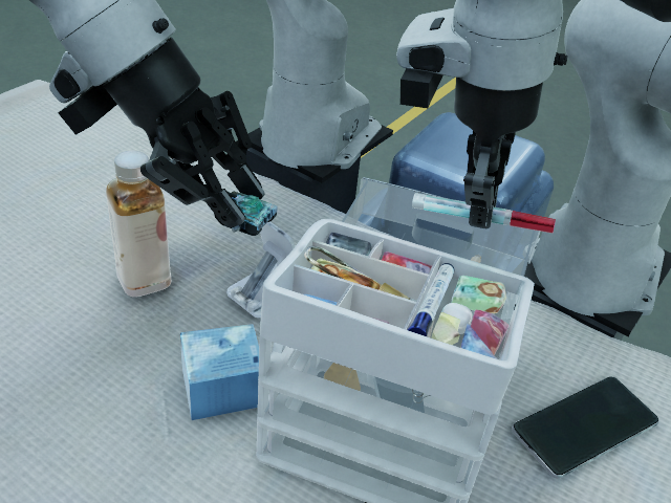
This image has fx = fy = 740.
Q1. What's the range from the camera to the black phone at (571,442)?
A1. 0.810 m

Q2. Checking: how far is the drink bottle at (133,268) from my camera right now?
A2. 0.902 m

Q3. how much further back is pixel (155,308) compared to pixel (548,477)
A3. 0.141 m

